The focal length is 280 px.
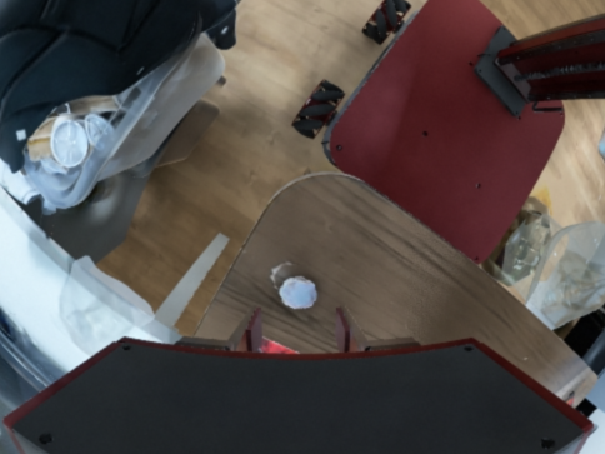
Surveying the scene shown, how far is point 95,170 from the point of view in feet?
0.992

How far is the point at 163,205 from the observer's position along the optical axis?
0.945m

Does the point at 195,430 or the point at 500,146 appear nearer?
the point at 195,430

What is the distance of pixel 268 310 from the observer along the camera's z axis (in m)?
0.216

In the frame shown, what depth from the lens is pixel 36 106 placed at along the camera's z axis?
0.215 meters

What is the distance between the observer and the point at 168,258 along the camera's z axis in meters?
1.009

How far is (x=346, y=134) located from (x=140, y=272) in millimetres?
989

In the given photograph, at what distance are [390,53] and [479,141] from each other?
29.4 cm

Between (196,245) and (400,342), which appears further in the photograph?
(196,245)

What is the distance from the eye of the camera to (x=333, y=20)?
0.754m

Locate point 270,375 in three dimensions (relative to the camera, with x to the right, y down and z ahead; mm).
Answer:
(-11, 50, 84)

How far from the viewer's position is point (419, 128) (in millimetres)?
545

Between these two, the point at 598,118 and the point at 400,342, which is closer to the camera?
the point at 400,342

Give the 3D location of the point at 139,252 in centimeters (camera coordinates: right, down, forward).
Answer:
(-66.7, 10.4, 100.1)

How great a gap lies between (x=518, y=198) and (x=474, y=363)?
73.9 cm

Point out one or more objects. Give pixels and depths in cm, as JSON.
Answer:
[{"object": "clear bag", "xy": [84, 307], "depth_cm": 25.7}, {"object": "plastic bin", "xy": [174, 91], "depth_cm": 40.3}]

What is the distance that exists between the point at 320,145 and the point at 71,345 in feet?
2.804

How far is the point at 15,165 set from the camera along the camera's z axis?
23.5 centimetres
